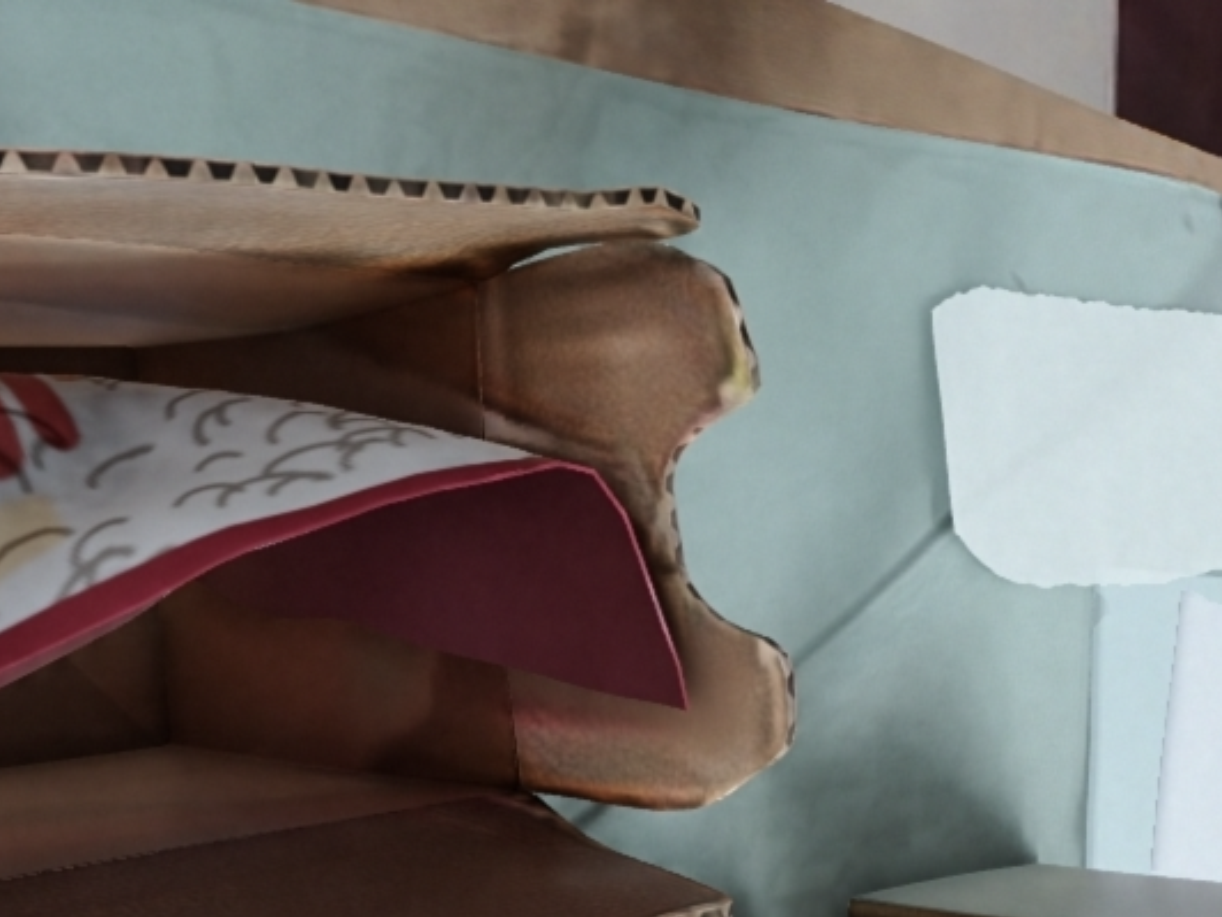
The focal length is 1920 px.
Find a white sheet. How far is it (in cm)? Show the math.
Pixel: (1158, 449)
Opposite edges: (1140, 308), (1148, 583)
Apparent span = √((1148 − 1140)² + (583 − 308)²) = 275 px
True span ≈ 10.4 cm
Distance = focal length × true span ÷ apparent span = 1920 × 10.4 ÷ 275 = 72.6 cm
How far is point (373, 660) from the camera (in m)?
0.400
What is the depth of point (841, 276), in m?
0.627
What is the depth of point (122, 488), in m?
0.325
